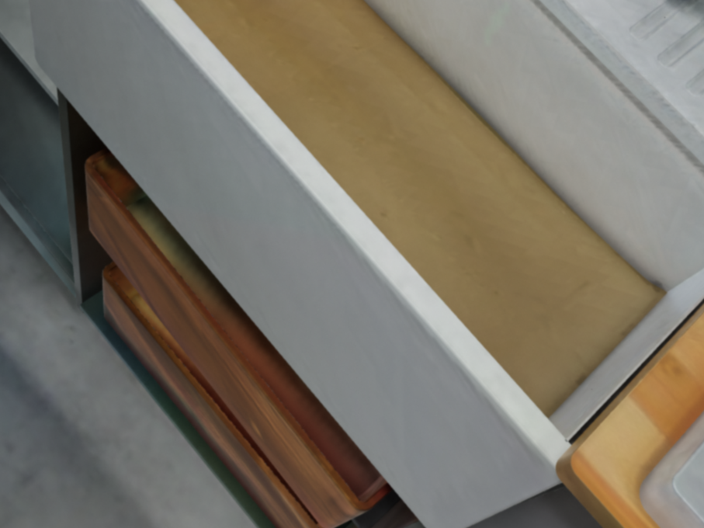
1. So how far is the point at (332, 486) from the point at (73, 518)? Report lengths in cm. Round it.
35 centimetres.
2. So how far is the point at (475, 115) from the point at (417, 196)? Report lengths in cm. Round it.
8 centimetres.
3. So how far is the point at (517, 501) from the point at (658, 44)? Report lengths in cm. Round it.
22 centimetres.
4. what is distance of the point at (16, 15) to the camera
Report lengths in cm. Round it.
67 centimetres.
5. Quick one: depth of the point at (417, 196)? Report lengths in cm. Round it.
44 centimetres.
